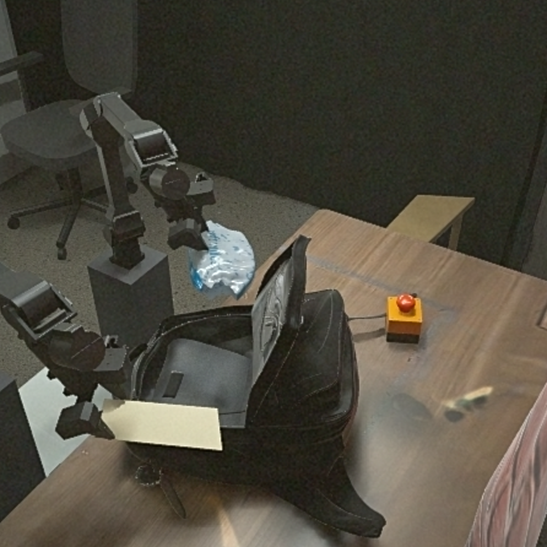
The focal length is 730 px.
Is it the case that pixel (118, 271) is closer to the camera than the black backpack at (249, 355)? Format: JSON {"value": false}
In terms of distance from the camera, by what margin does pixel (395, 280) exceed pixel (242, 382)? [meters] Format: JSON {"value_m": 0.31}
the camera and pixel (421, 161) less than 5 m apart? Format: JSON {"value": true}
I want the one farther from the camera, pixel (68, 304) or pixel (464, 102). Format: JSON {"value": "pixel (464, 102)"}
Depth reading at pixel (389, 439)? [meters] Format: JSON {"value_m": 1.37}
